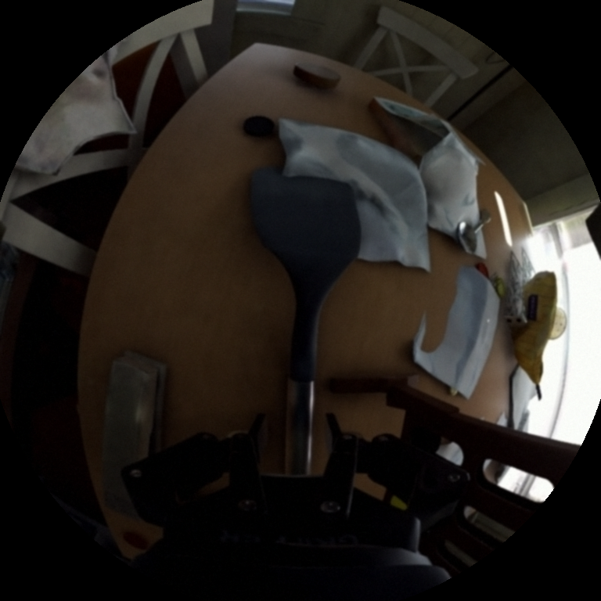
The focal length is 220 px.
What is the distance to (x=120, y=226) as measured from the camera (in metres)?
0.137

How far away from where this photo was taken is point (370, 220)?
18.8 centimetres

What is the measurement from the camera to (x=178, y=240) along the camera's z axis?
15.0cm

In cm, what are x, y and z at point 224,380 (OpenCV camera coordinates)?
(-5.6, 6.0, 14.9)

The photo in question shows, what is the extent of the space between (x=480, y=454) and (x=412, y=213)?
0.715 ft

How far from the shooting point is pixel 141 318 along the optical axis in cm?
13.7

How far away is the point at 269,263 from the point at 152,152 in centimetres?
17.5

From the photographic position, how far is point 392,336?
187mm

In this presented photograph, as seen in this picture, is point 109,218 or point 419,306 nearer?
point 419,306

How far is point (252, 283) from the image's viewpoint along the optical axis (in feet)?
0.530

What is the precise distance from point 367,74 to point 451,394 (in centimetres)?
56.9

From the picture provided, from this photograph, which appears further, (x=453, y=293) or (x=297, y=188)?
(x=453, y=293)

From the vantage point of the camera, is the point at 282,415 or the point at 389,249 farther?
the point at 389,249

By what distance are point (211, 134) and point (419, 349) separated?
0.306 metres

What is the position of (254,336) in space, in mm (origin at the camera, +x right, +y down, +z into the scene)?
(-34, 27, 158)

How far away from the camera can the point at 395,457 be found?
76mm

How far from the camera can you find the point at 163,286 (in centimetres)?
14.4

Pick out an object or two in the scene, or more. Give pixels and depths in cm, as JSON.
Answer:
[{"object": "spatula", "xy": [295, 220], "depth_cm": 14.7}, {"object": "openwork metal holder", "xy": [521, 322], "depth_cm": 22.0}, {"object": "napkin", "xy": [307, 145], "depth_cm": 16.9}, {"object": "chair", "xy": [428, 102], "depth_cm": 50.6}]
